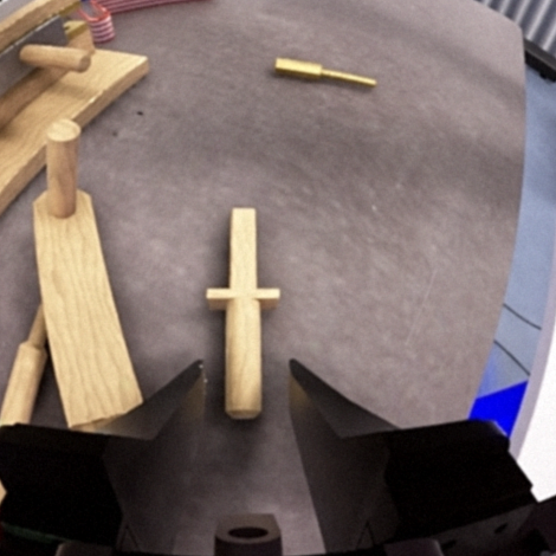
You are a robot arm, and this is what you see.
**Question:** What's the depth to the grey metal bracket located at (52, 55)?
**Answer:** Approx. 6.2 in

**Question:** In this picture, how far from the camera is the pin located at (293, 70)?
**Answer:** Approx. 9.3 in

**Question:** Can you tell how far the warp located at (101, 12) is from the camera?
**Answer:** Approx. 10.2 in

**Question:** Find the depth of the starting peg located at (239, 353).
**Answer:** Approx. 5.5 in

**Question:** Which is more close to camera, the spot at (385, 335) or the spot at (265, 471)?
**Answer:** The spot at (265, 471)

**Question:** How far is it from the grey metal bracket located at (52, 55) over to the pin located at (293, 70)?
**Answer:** Approx. 6.5 in

